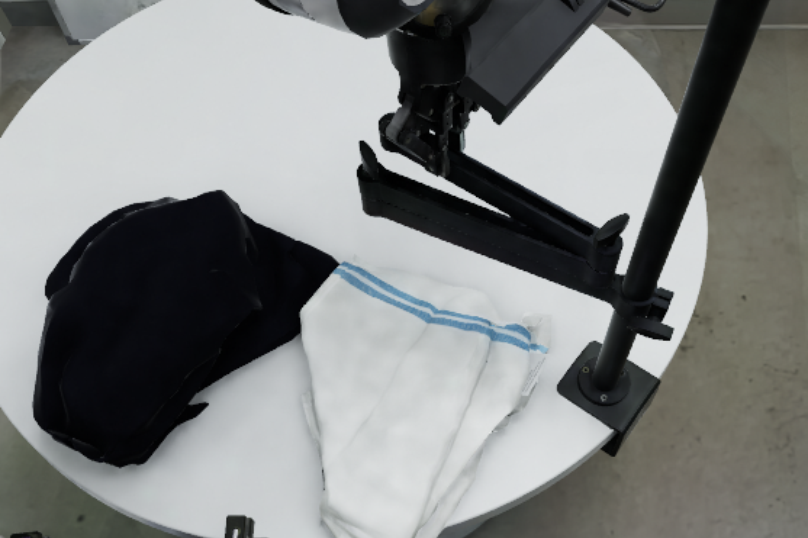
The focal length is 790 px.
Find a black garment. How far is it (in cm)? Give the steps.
Position in the image: (118, 305)
Opposite edges: (33, 415), (261, 224)
Span in pixels = √((261 − 33)² + (415 − 224)²) = 297 px
Real span ≈ 30.7 cm
Depth = focal length × real span ÷ span in pixels = 790 × 30.7 ÷ 297 = 81.7 cm
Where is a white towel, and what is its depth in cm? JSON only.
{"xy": [462, 377], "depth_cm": 77.6}
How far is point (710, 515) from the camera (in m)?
1.479
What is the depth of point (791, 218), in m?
1.849
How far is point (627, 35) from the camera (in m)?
2.180
